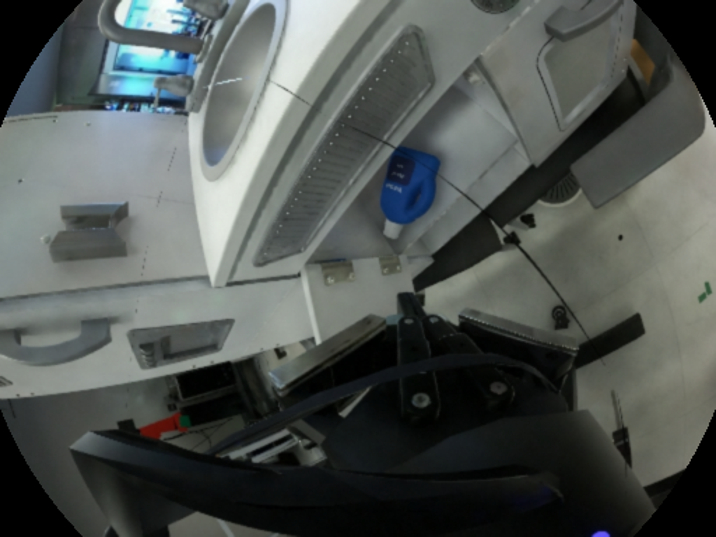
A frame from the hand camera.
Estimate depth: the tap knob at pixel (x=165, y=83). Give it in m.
About 0.187 meters from the camera.

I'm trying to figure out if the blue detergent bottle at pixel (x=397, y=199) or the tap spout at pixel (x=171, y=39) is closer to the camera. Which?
The tap spout is in front.

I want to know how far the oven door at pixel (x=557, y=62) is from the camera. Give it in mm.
Roughly 143 millimeters from the viewpoint.

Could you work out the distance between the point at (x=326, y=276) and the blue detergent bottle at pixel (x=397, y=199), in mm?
147 millimeters

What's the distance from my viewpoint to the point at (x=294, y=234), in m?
The camera is 0.192 meters from the point at (x=294, y=234).

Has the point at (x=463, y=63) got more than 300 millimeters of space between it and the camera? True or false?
false

